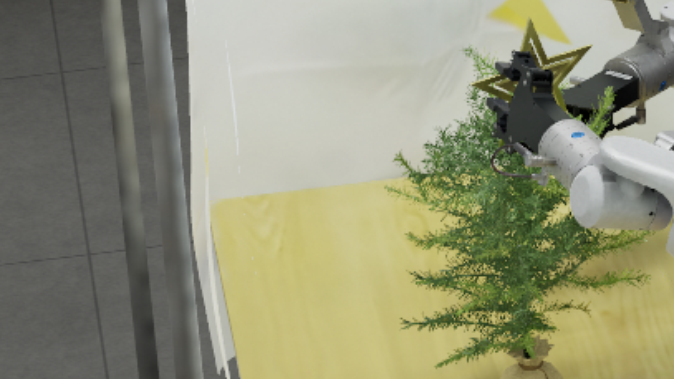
The z-distance from the camera to the surface at (578, 361) is 16 feet.
Straight-line distance, the surface at (361, 297) to the surface at (578, 361): 1 foot.
The z-distance from the camera to the surface at (504, 303) is 15 feet.
